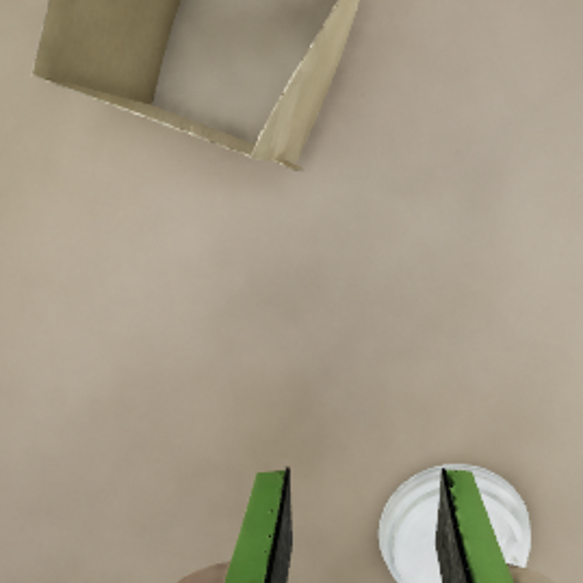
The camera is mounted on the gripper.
The approach depth from the fingertips to the surface at (x=477, y=124) is about 15.1 cm.
The lateral and vertical move bringing the gripper in line with the surface at (x=477, y=124) is 6.5 cm right and 10.9 cm up.
